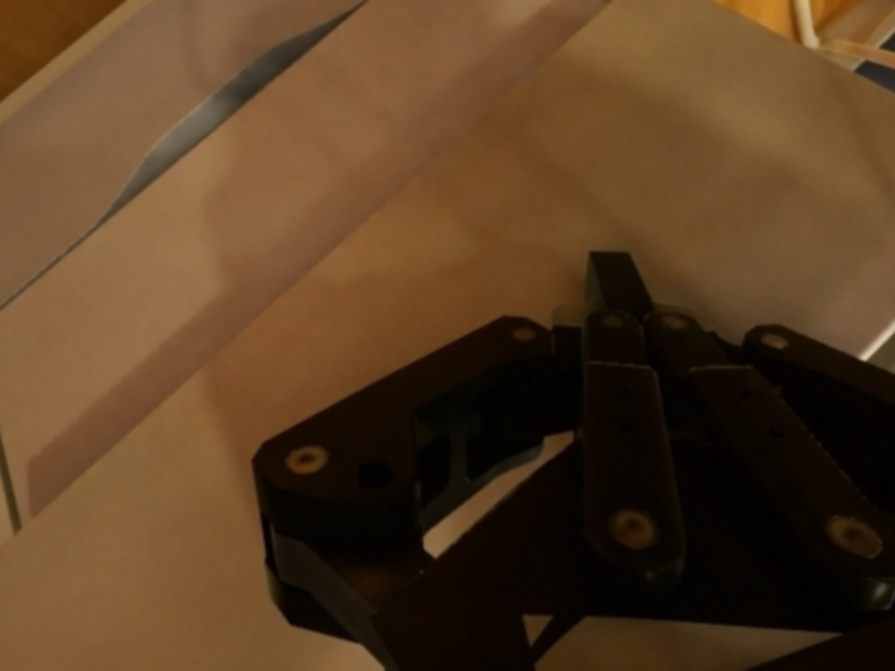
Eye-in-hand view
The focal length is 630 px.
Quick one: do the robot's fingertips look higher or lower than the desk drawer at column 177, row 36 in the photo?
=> Lower.
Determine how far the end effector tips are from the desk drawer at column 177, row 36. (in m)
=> 0.329 m.
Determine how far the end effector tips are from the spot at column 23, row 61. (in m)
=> 0.443 m.
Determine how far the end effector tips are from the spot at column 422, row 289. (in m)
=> 0.061 m.
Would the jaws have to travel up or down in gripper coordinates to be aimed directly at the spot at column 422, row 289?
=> Down.
